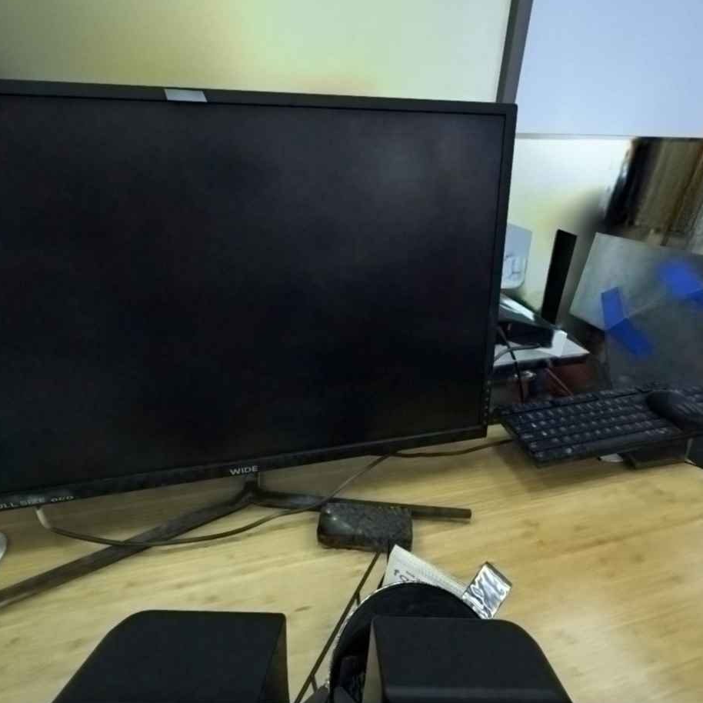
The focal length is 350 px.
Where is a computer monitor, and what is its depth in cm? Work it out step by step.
Position in the image: (364, 216)
Opposite edges: (223, 516), (244, 90)
Span in the image = √((244 − 223)² + (516 − 90)²) = 427 px
Real span ≈ 51.3 cm
Distance = focal length × real span / span in the image = 350 × 51.3 / 427 = 42.0 cm
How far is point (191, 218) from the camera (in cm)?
36.8
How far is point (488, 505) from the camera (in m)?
0.510
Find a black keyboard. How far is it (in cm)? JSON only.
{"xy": [542, 436], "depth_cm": 53.6}
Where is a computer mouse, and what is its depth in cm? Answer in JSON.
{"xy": [666, 406], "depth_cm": 56.8}
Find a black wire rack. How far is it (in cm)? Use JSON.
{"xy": [307, 683], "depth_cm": 24.9}
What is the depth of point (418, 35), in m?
1.340
